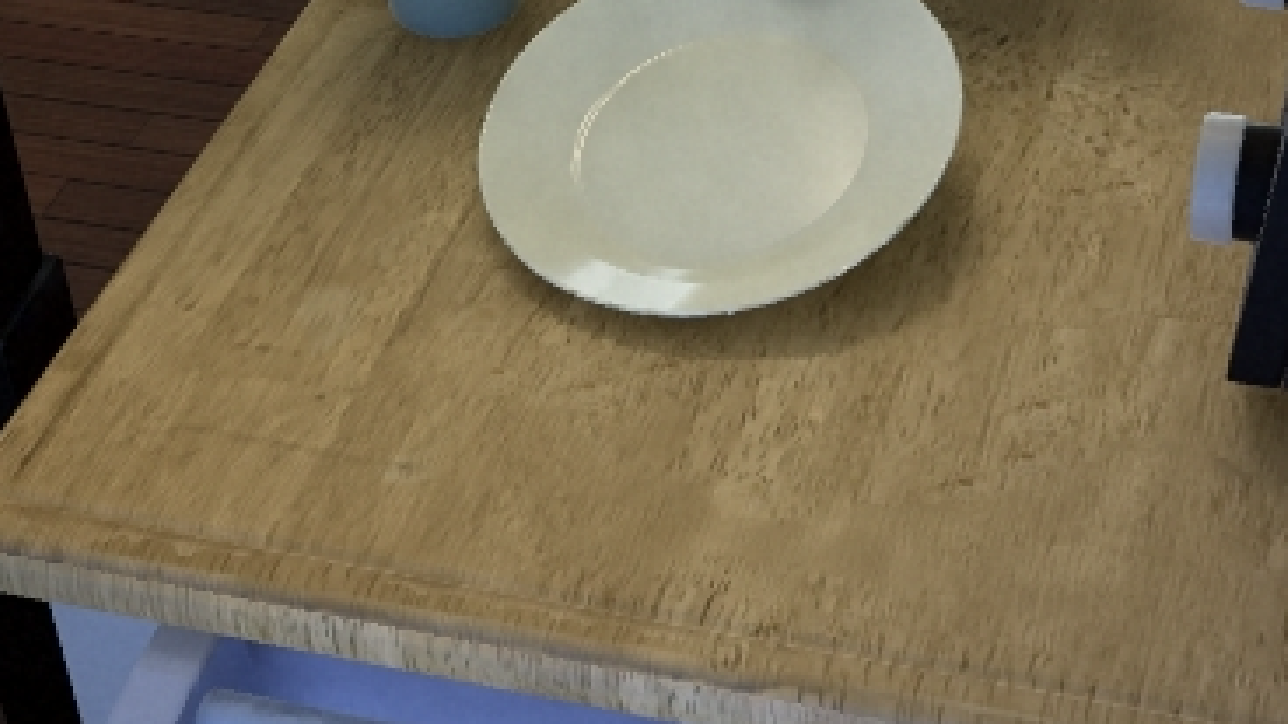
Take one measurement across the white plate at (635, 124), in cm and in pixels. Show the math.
True span: about 17.0 cm
Edge pixels: (483, 129), (958, 129)
Span in pixels = 958 - 483 = 475 px
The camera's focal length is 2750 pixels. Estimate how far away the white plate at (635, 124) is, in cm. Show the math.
Depth = focal length * true span / span in pixels = 2750 * 17.0 / 475 = 98.4 cm
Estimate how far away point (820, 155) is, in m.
0.95
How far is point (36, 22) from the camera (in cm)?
277.1
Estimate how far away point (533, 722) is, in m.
0.86
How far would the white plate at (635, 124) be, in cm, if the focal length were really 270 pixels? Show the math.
Depth = focal length * true span / span in pixels = 270 * 17.0 / 475 = 9.7 cm
